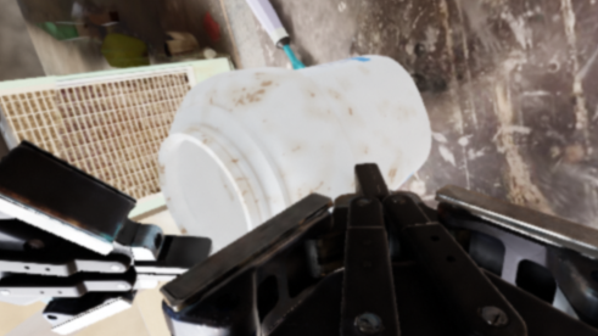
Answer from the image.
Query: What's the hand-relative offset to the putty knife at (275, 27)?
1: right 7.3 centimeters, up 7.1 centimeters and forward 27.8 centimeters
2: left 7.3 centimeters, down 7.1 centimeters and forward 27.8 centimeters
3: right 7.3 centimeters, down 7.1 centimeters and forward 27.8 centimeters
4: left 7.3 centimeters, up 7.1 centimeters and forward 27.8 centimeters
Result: 4
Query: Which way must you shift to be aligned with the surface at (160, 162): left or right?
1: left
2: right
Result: 1
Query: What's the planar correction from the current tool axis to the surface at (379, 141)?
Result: Right 1.3 centimeters and up 0.7 centimeters.
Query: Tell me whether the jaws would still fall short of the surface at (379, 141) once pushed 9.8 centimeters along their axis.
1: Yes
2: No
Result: 2
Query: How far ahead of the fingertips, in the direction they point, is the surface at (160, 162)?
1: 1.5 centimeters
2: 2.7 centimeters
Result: 2
